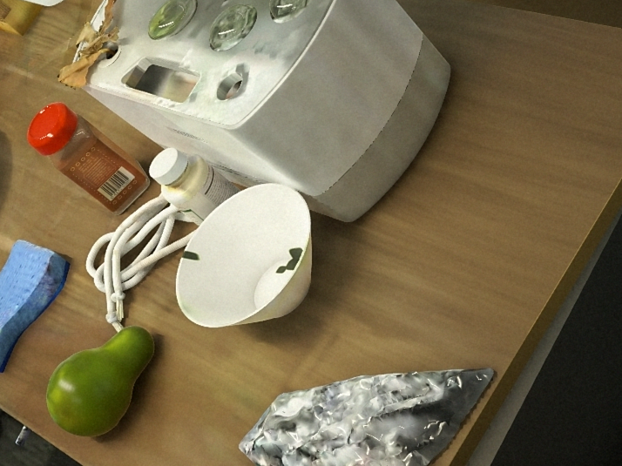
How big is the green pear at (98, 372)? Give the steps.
Real span: about 9.0 cm
Edges: (69, 432), (120, 330)
Apparent span = sqrt((120 - 69)^2 + (432 - 330)^2) = 114 px
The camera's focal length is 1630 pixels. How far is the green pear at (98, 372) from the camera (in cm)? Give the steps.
Depth = focal length * real span / apparent span = 1630 * 9.0 / 114 = 128.7 cm
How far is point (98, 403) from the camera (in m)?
1.22
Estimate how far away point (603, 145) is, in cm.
108.5
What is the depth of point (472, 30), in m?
1.23
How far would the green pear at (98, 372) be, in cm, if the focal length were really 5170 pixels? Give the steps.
Depth = focal length * real span / apparent span = 5170 * 9.0 / 114 = 408.2 cm
